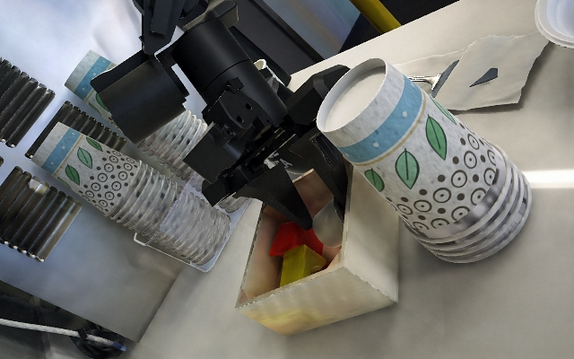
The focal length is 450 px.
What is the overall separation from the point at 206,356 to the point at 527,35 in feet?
1.529

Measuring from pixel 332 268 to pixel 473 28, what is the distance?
0.323 m

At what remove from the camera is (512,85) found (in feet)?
1.241

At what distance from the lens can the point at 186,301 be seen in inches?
25.59

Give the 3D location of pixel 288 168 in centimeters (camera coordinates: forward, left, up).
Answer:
(55.6, -0.2, 1.4)

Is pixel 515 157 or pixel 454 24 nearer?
pixel 515 157

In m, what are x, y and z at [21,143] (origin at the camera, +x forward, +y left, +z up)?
(0.621, 0.365, 0.050)

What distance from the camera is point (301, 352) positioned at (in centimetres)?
40.2

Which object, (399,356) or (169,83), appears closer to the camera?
(399,356)

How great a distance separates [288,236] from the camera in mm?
445

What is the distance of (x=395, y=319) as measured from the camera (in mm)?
343

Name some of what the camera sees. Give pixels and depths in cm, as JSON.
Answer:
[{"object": "white paper napkin", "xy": [473, 62], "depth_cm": 43.0}, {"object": "stacked paper cup", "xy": [98, 187], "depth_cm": 57.4}]

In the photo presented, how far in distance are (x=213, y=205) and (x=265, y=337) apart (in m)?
0.143

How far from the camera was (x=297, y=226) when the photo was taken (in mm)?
445

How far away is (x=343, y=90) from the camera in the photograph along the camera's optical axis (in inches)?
12.33

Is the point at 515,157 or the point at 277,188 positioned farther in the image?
the point at 277,188

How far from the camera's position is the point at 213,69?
15.30 inches

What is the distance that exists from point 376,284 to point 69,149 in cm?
41.8
